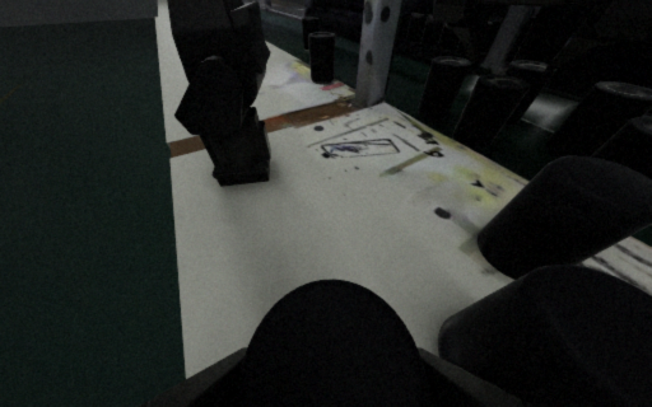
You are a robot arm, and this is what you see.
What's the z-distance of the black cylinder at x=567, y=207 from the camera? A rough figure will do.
13 cm
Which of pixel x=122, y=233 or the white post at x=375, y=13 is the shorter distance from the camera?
The white post at x=375, y=13
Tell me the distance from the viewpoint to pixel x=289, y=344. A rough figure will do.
6 cm
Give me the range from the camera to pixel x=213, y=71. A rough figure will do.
16 cm
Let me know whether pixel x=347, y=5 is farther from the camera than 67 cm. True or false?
True
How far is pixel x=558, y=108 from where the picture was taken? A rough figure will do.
44 cm
